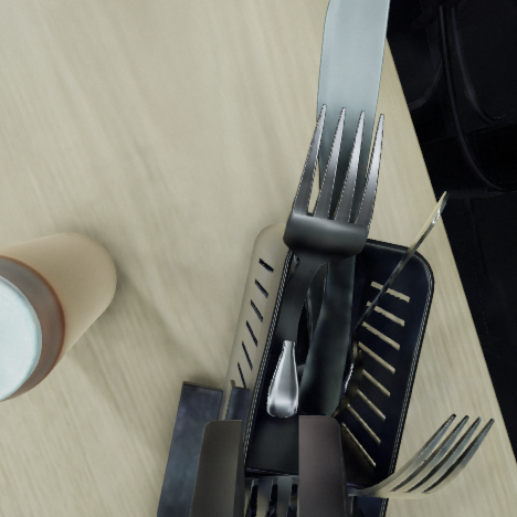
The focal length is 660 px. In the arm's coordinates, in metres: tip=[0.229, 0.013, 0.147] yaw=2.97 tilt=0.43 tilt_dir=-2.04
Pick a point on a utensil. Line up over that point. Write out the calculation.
Utensil: at (287, 401)
Spot straight below the gripper: (224, 284)
Error right in the picture: about 0.027 m
Error up in the picture: about -0.049 m
Picture right, in the arm's axes = (cos(yaw), sin(yaw)) = (cos(2.97), sin(2.97)) = (-0.985, 0.171)
Picture up, in the arm's axes = (-sin(yaw), cos(yaw)) = (-0.171, -0.985)
Move = error right * picture right + error up * picture up = 0.027 * (-0.985, 0.171) + (-0.049) * (-0.171, -0.985) = (-0.018, 0.053) m
New position = tip + move = (0.229, 0.013) + (-0.018, 0.053) = (0.211, 0.066) m
Distance to move = sqrt((-0.018)^2 + 0.053^2) = 0.056 m
Lined up before the move (within 0.02 m)? 0.056 >= 0.02, so no
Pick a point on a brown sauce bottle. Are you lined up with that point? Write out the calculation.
Brown sauce bottle: at (67, 302)
Spot straight below the gripper: (224, 284)
Error right in the picture: about -0.057 m
Error up in the picture: about 0.011 m (measured parallel to the ground, though from here the point appears below the landing spot)
Picture right, in the arm's axes = (cos(yaw), sin(yaw)) = (cos(2.97), sin(2.97)) = (-0.985, 0.171)
Picture up, in the arm's axes = (-sin(yaw), cos(yaw)) = (-0.171, -0.985)
Move = error right * picture right + error up * picture up = -0.057 * (-0.985, 0.171) + 0.011 * (-0.171, -0.985) = (0.054, -0.021) m
New position = tip + move = (0.229, 0.013) + (0.054, -0.021) = (0.283, -0.008) m
Distance to move = sqrt(0.054^2 + (-0.021)^2) = 0.058 m
Lined up (within 0.02 m)? 0.058 >= 0.02, so no
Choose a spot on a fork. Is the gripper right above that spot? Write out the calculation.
Fork: at (302, 233)
Spot straight below the gripper: (224, 284)
Error right in the picture: about 0.020 m
Error up in the picture: about 0.034 m
Picture right, in the arm's axes = (cos(yaw), sin(yaw)) = (cos(2.97), sin(2.97)) = (-0.985, 0.171)
Picture up, in the arm's axes = (-sin(yaw), cos(yaw)) = (-0.171, -0.985)
Move = error right * picture right + error up * picture up = 0.020 * (-0.985, 0.171) + 0.034 * (-0.171, -0.985) = (-0.026, -0.030) m
New position = tip + move = (0.229, 0.013) + (-0.026, -0.030) = (0.203, -0.017) m
Distance to move = sqrt((-0.026)^2 + (-0.030)^2) = 0.040 m
Lined up (within 0.02 m)? 0.040 >= 0.02, so no
